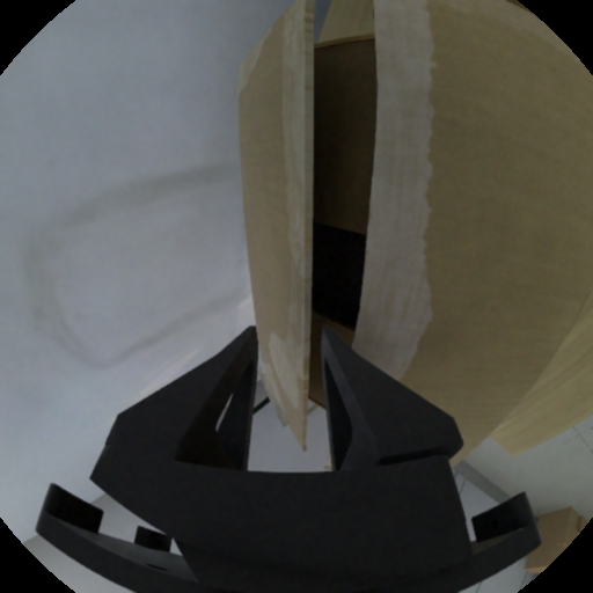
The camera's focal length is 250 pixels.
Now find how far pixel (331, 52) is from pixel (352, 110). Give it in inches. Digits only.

1.6

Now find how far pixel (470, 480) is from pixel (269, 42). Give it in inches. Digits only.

79.3

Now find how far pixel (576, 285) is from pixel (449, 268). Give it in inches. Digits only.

2.8

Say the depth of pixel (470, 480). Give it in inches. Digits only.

42.3

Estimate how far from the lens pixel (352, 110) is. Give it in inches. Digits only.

4.3

